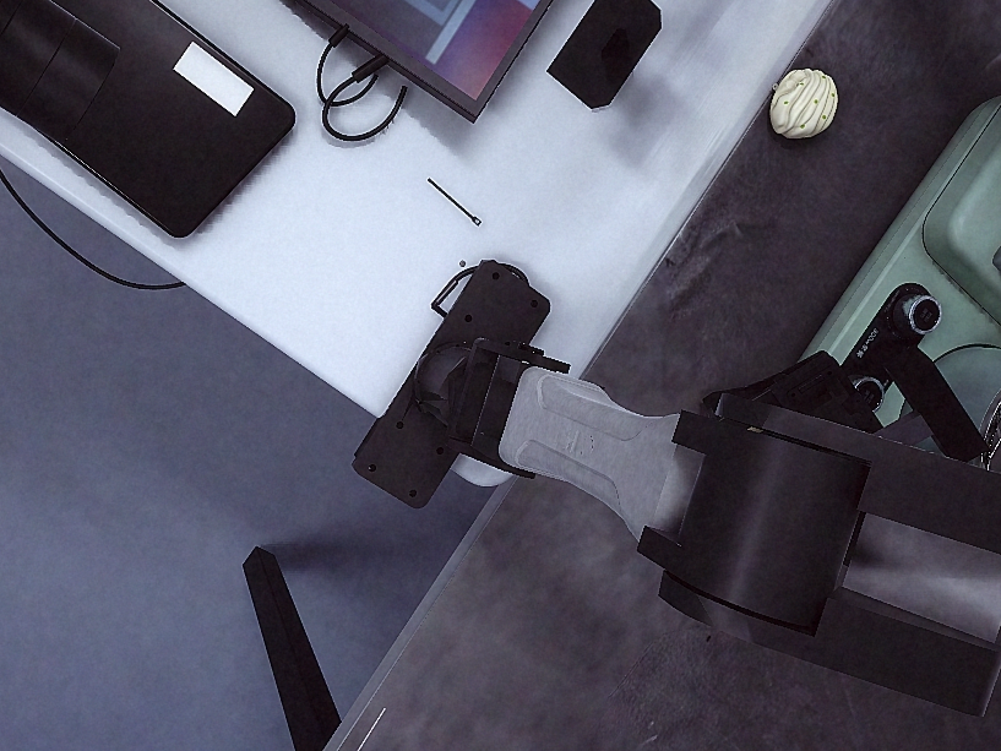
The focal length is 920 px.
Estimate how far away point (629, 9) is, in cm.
74.2
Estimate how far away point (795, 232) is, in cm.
81.5
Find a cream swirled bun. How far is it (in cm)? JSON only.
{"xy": [789, 110], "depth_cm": 77.3}
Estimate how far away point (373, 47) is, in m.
0.662
